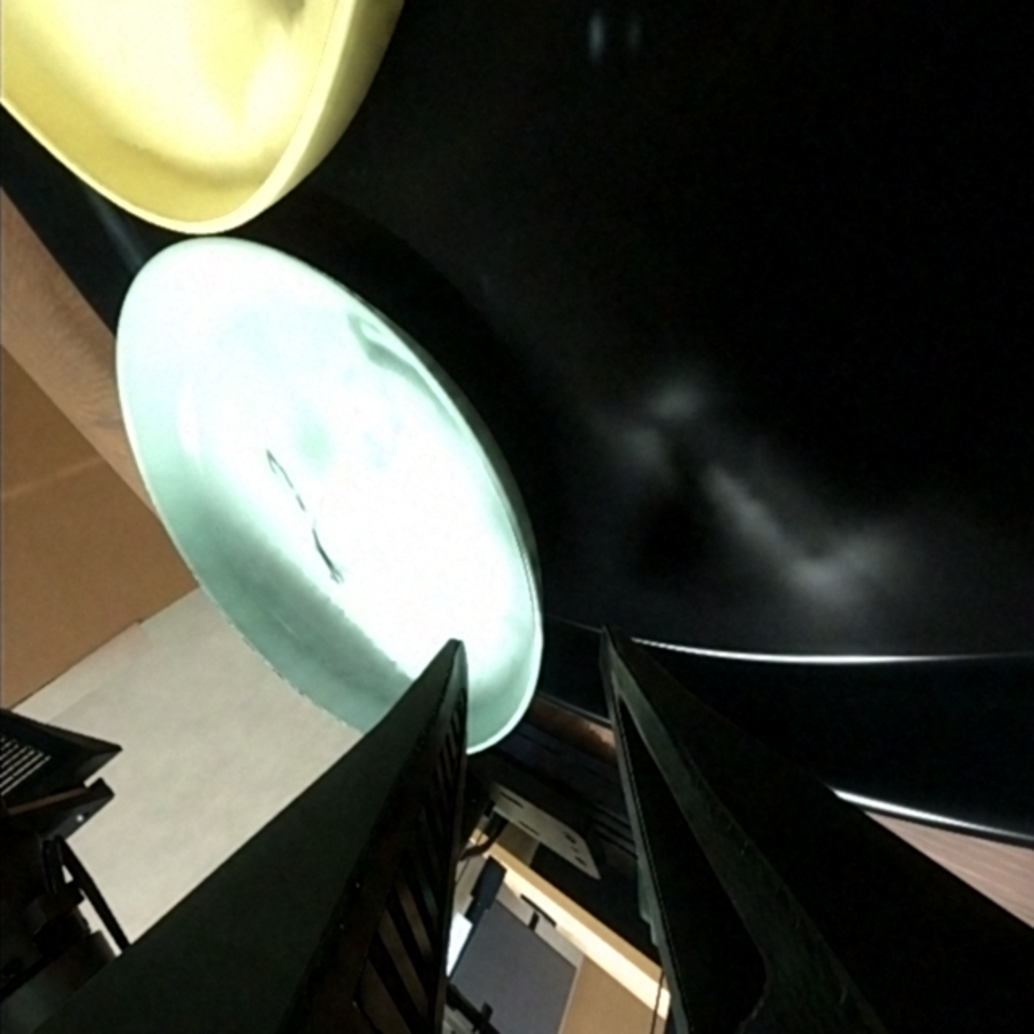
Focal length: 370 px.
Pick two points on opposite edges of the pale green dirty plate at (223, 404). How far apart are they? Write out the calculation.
Physical size ≈ 17.4 cm
Edges: (161, 250), (506, 733)
Size in the image = sqrt((506 - 161)^2 + (733 - 250)^2) = 594 px
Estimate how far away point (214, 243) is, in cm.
8.6
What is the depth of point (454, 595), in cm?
13.0
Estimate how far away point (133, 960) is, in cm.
3.0
